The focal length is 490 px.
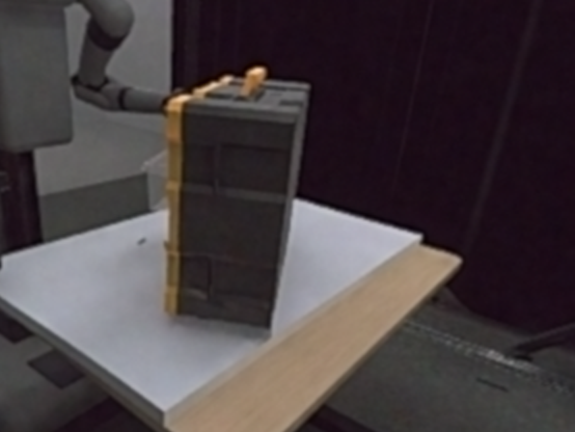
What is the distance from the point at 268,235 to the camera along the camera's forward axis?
63.8 centimetres

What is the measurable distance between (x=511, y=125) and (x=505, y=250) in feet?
1.539

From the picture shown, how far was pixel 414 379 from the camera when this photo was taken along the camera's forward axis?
1623mm

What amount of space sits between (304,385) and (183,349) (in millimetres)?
168

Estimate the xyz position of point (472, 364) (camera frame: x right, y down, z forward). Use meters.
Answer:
(0.617, 0.534, 1.753)

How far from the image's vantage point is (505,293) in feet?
6.709

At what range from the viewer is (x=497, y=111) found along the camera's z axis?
212.5 cm

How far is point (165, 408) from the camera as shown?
52.3cm

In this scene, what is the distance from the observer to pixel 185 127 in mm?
600

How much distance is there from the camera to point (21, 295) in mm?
702

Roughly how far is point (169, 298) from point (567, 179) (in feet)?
5.636

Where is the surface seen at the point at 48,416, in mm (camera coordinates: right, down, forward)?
(-550, 460, 1003)

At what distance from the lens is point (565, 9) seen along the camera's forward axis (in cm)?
182.5

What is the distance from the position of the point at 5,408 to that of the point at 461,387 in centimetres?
135.1

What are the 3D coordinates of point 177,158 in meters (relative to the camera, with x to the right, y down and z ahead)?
(-0.147, -0.067, 0.619)

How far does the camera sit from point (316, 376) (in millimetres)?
655
